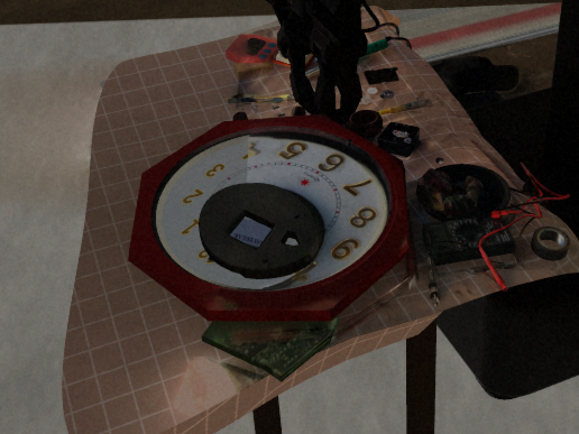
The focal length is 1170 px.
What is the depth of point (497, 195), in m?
1.871
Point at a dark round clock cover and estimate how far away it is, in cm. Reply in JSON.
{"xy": [308, 223], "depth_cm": 173.1}
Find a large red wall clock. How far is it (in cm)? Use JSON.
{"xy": [172, 205], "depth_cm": 178.8}
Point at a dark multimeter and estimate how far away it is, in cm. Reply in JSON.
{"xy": [450, 250], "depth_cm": 173.5}
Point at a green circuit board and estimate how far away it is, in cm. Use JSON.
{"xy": [251, 339], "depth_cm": 160.0}
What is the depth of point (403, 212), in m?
1.758
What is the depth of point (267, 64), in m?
2.164
